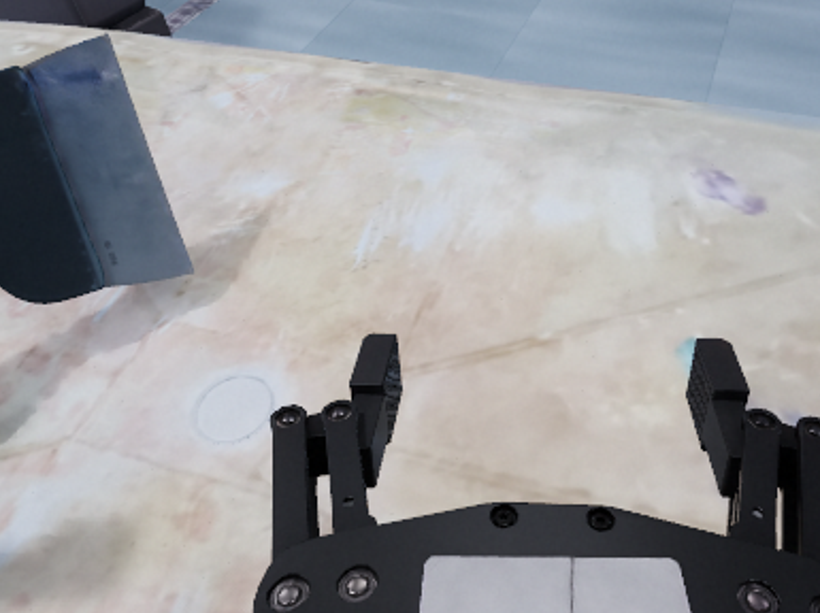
Operator: The gripper tips — how far from the white cap? Give it in cm.
Robot: 33.3 cm
Operator: how to center the jaws on the point at column 167, row 511? left or right, up or down, how much
Give it in cm.
Robot: 20.5 cm to the left, 22.4 cm down
Operator: How far to go forward till I'm level with the black scraper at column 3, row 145? Give it in cm.
Robot: 24.6 cm
Operator: Is the black scraper leftward or rightward of the gripper?
Robot: left
Operator: The point at column 167, row 511: still ahead of the fingertips after they advance 5.2 cm in the direction they face?
Robot: yes
